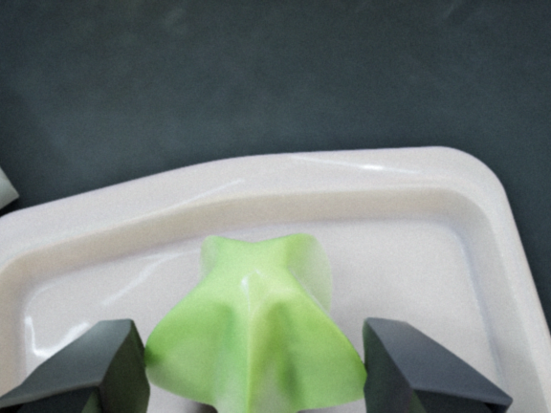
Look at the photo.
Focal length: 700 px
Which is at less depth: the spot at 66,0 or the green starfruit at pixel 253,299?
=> The green starfruit at pixel 253,299.
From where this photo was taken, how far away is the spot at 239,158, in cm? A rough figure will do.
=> 20 centimetres.
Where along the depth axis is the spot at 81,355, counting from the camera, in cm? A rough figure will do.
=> 13 centimetres.
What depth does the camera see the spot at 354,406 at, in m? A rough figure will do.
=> 0.18 metres.
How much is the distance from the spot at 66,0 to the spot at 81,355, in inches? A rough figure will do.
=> 5 inches.
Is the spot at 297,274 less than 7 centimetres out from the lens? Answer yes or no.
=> No.
